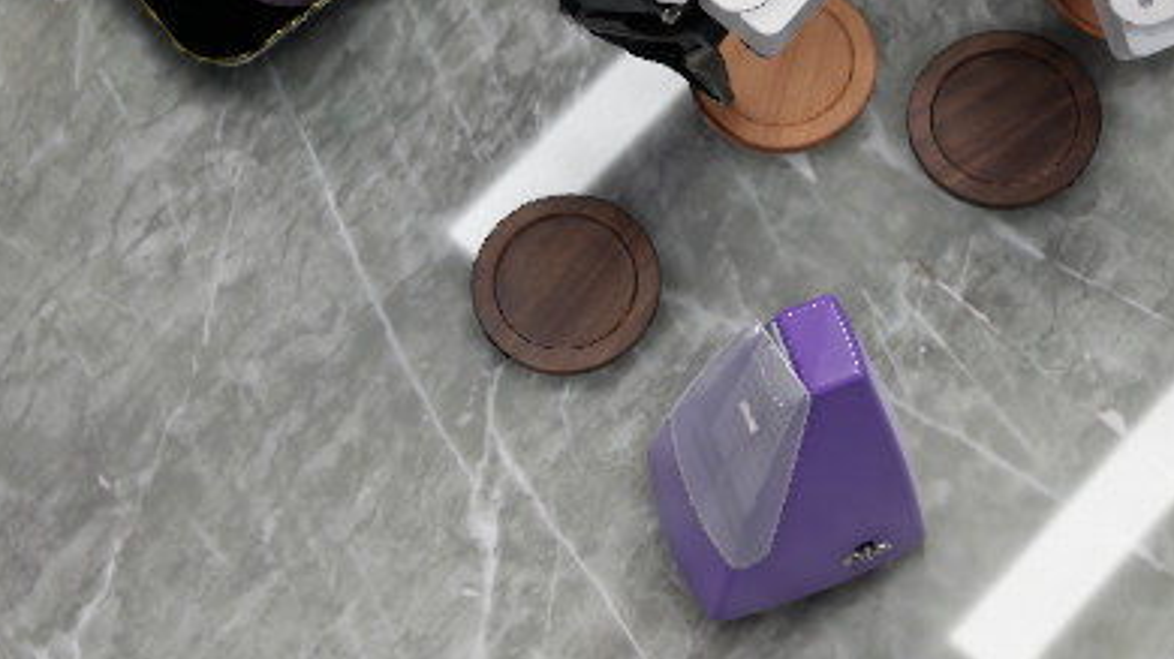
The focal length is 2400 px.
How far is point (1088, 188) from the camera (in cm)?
113.5
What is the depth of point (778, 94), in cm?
116.0
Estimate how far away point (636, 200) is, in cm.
116.1
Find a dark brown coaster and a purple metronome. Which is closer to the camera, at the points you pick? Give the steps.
Dark brown coaster: pixel (1028, 139), depth ≈ 113.9 cm
Purple metronome: pixel (853, 458), depth ≈ 97.5 cm
Depths: 97.5 < 113.9
Closer to the camera: purple metronome
